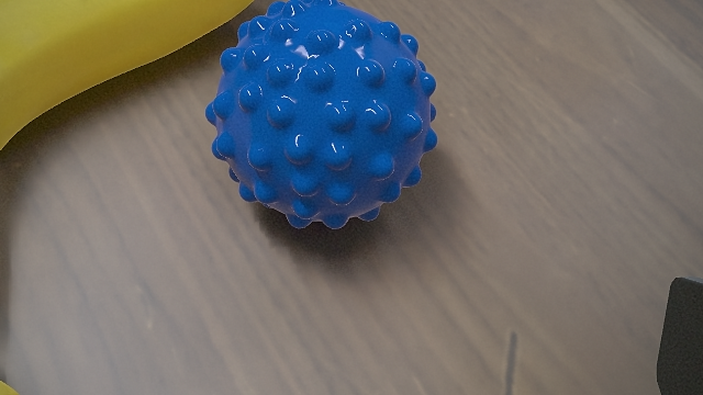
<question>closer one? the spot at pixel [525, 306] / the blue spiky ball at [315, 125]
Tell me briefly.</question>
<answer>The blue spiky ball at [315, 125] is closer to the camera.</answer>
<question>What is the distance between the spot at pixel [342, 264] and the spot at pixel [501, 254], measured point to point? Tell me briefly.</question>
<answer>My estimate is 4.6 cm.</answer>
<question>Give the depth of the spot at pixel [342, 264] relative to the camera. Tell me briefly.</question>
<answer>22.8 cm, roughly.</answer>
<question>Give the 3D distance separating the blue spiky ball at [315, 125] and the spot at pixel [54, 295]. Tell me briefly.</question>
<answer>Just about 8.9 cm.</answer>
<question>In three-dimensional space, how far apart are the spot at pixel [698, 260] and the spot at pixel [149, 8]? Tell me briefly.</question>
<answer>The distance is about 17.6 cm.</answer>
<question>Can you tell how far the spot at pixel [698, 260] is from the camera? Tell me briefly.</question>
<answer>It's 23.1 cm away.</answer>
